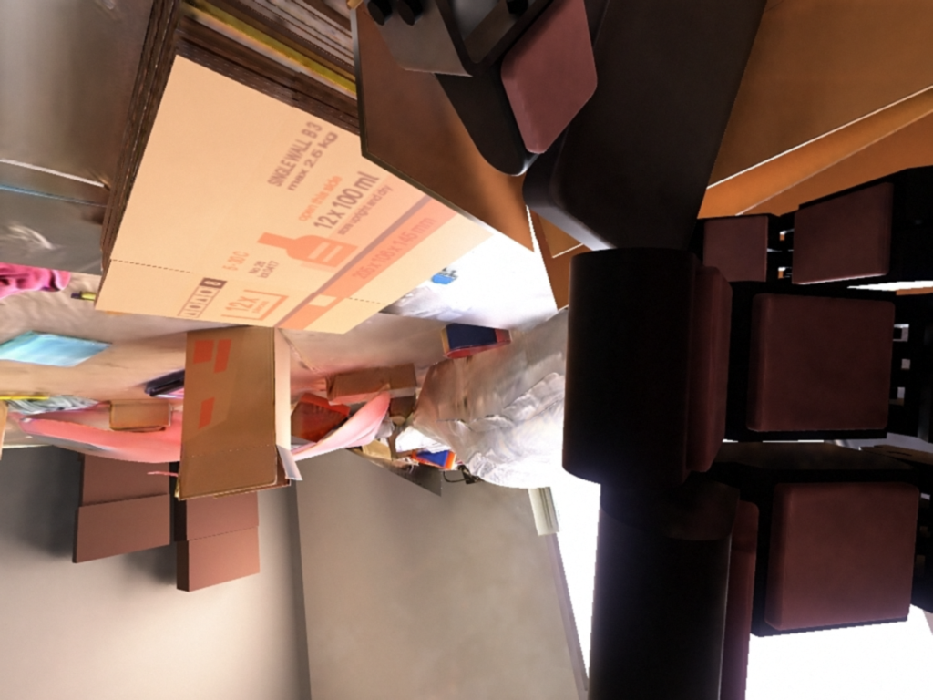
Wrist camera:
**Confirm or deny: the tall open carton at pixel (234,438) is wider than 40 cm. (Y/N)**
N

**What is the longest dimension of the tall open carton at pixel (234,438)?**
30.1 cm

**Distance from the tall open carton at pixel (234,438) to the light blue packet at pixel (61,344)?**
32.9 cm

